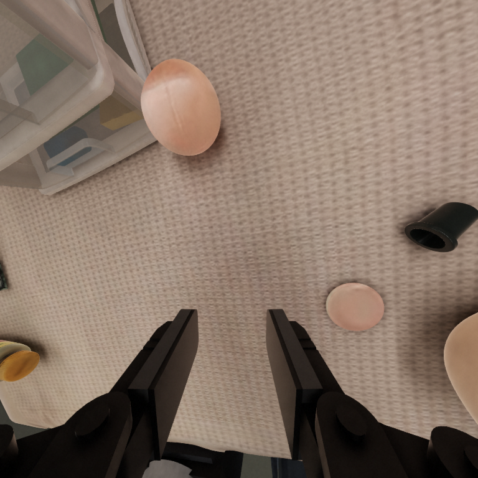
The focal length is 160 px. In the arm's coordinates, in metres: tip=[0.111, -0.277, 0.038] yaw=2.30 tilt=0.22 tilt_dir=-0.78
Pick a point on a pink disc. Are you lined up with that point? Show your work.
Pink disc: at (340, 302)
Spot straight below the gripper: (257, 263)
Offset right in the image ~ 0.082 m
Offset up in the image ~ -0.031 m
Image right, in the arm's axes = (cos(yaw), sin(yaw)) = (cos(2.30), sin(2.30)) = (-0.666, 0.746)
Image up, in the arm's axes = (-sin(yaw), cos(yaw)) = (-0.746, -0.666)
Move = offset right * image right + offset up * image up = 0.082 * (-0.666, 0.746) + (-0.031) * (-0.746, -0.666) = (-0.031, 0.082) m
Target = tip + move = (0.111, -0.277) + (-0.031, 0.082) = (0.080, -0.195) m
Length of the move = sqrt((-0.031)**2 + 0.082**2) = 0.088 m
Lined up (within 0.02 m)? 0.088 >= 0.02, so no
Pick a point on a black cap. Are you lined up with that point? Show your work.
Black cap: at (450, 224)
Spot straight below the gripper: (257, 263)
Offset right in the image ~ 0.138 m
Offset up in the image ~ 0.046 m
Image right, in the arm's axes = (cos(yaw), sin(yaw)) = (cos(2.30), sin(2.30)) = (-0.666, 0.746)
Image up, in the arm's axes = (-sin(yaw), cos(yaw)) = (-0.746, -0.666)
Move = offset right * image right + offset up * image up = 0.138 * (-0.666, 0.746) + 0.046 * (-0.746, -0.666) = (-0.126, 0.072) m
Target = tip + move = (0.111, -0.277) + (-0.126, 0.072) = (-0.015, -0.205) m
Length of the move = sqrt((-0.126)**2 + 0.072**2) = 0.145 m
Lined up (within 0.02 m)? 0.145 >= 0.02, so no
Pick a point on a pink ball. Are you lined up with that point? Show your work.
Pink ball: at (181, 109)
Spot straight below the gripper: (257, 263)
Offset right in the image ~ -0.049 m
Offset up in the image ~ 0.125 m
Image right, in the arm's axes = (cos(yaw), sin(yaw)) = (cos(2.30), sin(2.30)) = (-0.666, 0.746)
Image up, in the arm's axes = (-sin(yaw), cos(yaw)) = (-0.746, -0.666)
Move = offset right * image right + offset up * image up = -0.049 * (-0.666, 0.746) + 0.125 * (-0.746, -0.666) = (-0.061, -0.120) m
Target = tip + move = (0.111, -0.277) + (-0.061, -0.120) = (0.050, -0.397) m
Length of the move = sqrt((-0.061)**2 + (-0.120)**2) = 0.135 m
Lined up (within 0.02 m)? 0.135 >= 0.02, so no
